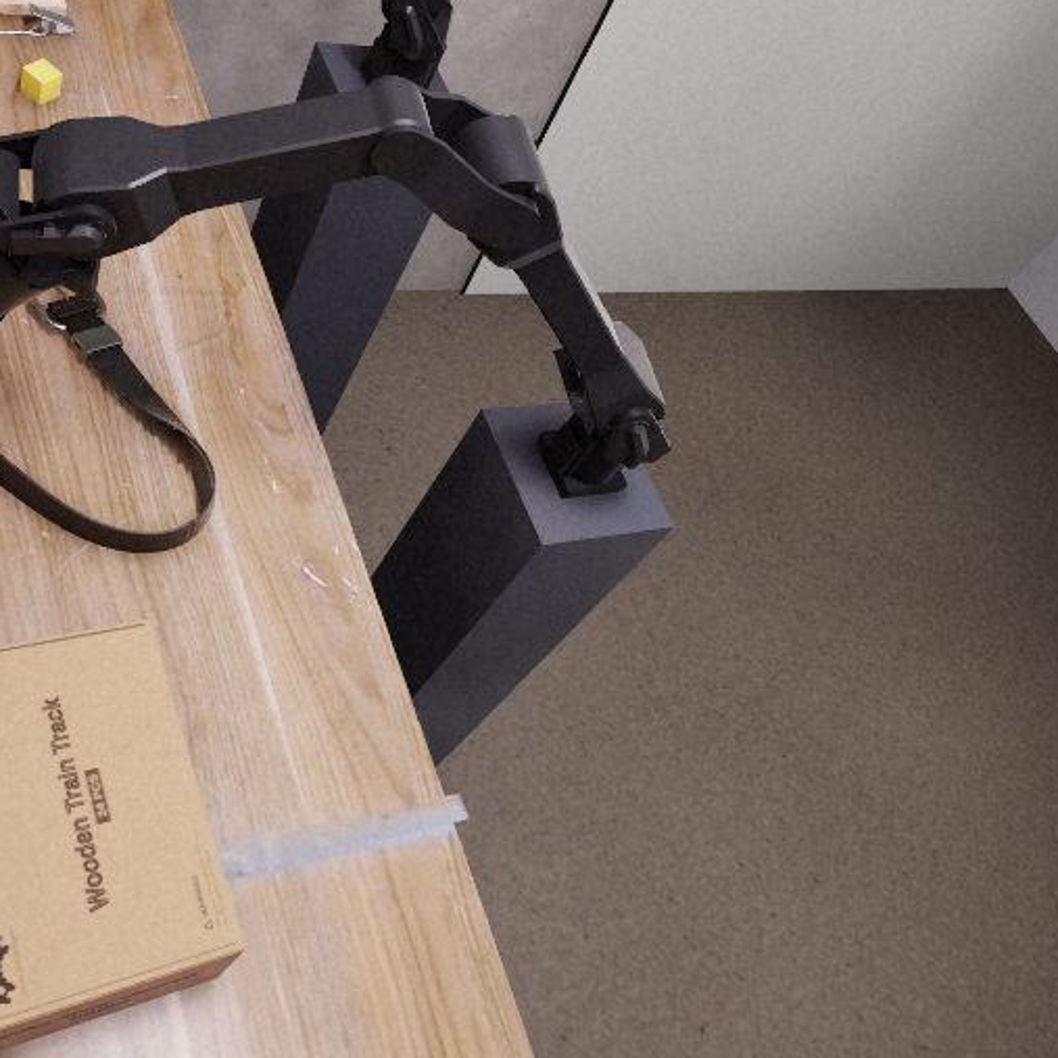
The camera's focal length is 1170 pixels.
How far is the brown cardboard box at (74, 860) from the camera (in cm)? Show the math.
Actual size ~ 21.0 cm
Endpoints: (35, 638), (102, 1016)
Size in pixels = sqrt((102 - 35)**2 + (1016 - 638)**2) = 384 px
Distance from the camera = focal length * actual size / size in pixels = 1170 * 21.0 / 384 = 64.0 cm
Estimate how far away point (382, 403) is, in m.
2.180
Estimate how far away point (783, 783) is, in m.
1.974
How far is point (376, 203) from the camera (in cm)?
130.5
